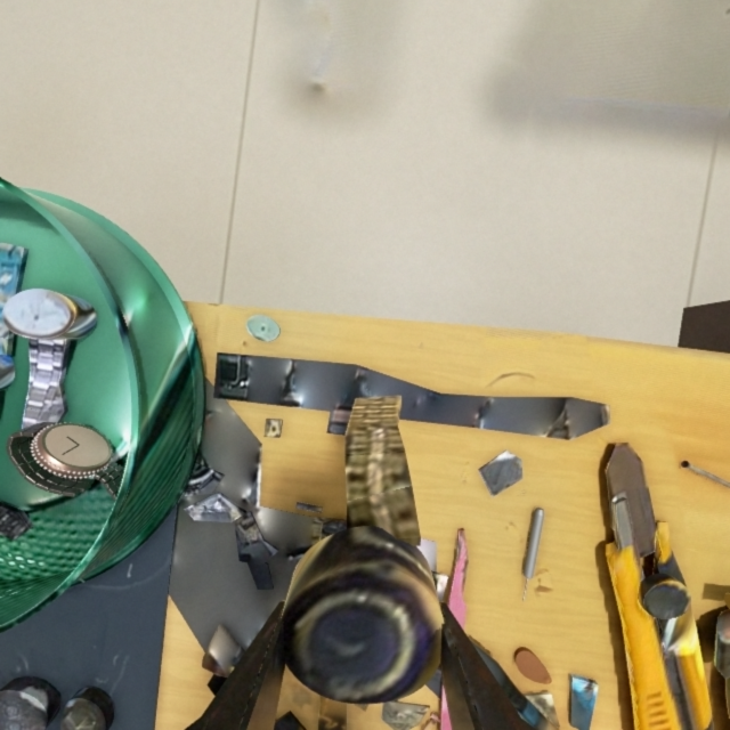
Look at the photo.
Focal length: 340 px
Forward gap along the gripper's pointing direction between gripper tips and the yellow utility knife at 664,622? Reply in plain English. Projected onto the approach axis, the distance from the fingertips to the yellow utility knife at 664,622 comes to 107 mm.
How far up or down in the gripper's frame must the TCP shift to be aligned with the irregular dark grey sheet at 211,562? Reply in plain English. For the arm to point straight at the irregular dark grey sheet at 211,562, its up/down shift in the tool frame is 94 mm down.
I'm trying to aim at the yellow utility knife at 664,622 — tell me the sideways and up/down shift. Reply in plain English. Before approaching the yellow utility knife at 664,622, the arm must first move 179 mm to the right and 114 mm down.
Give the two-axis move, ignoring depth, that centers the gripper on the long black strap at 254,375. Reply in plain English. The lateral and vertical move bringing the gripper in line with the long black strap at 254,375 is 70 mm to the left and 29 mm up.
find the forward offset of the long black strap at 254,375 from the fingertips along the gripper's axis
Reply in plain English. Moving straight along its axis, the tool tip reaches the level of the long black strap at 254,375 after 144 mm.
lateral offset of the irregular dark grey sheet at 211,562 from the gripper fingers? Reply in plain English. The TCP must translate sideways to align with the irregular dark grey sheet at 211,562, by 101 mm to the left.
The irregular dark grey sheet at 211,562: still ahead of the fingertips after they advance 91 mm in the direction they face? Yes
